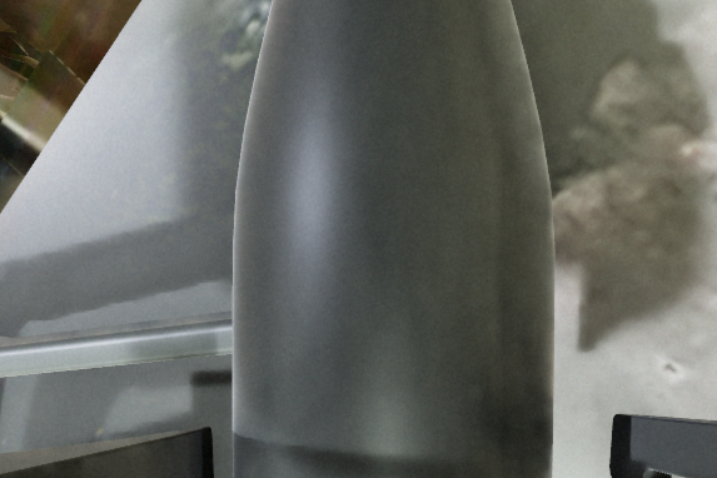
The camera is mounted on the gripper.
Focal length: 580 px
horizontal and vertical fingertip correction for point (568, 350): Right: 1.8 inches and up: 0.5 inches
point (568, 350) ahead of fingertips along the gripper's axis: 1.2 inches
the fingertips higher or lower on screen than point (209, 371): Lower
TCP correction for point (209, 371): Left: 2.2 inches and up: 0.1 inches
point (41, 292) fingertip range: 5.0 inches
